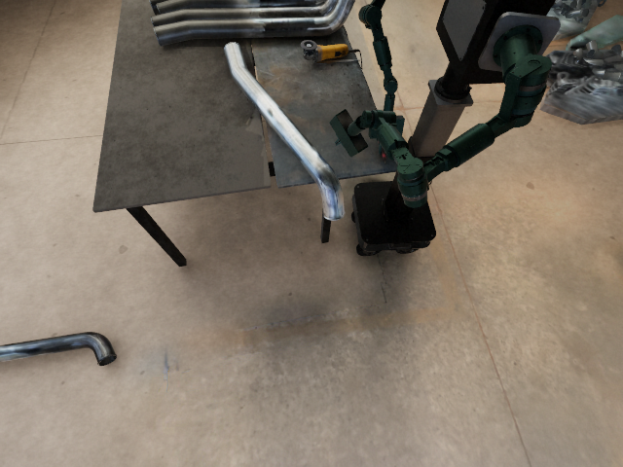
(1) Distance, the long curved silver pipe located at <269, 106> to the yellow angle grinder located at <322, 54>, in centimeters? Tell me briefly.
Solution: I'd say 54 cm.
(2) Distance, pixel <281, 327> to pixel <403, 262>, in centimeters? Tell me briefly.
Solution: I'd say 97 cm.
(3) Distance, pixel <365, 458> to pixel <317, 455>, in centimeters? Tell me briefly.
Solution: I'd say 27 cm.
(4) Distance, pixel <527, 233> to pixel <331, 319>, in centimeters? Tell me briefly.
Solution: I'd say 163 cm.
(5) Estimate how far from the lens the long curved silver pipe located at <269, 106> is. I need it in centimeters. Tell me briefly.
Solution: Looks like 164 cm.
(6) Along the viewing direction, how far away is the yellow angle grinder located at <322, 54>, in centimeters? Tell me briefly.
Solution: Somewhere near 189 cm.
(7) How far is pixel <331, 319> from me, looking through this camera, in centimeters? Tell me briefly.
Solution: I'd estimate 219 cm.
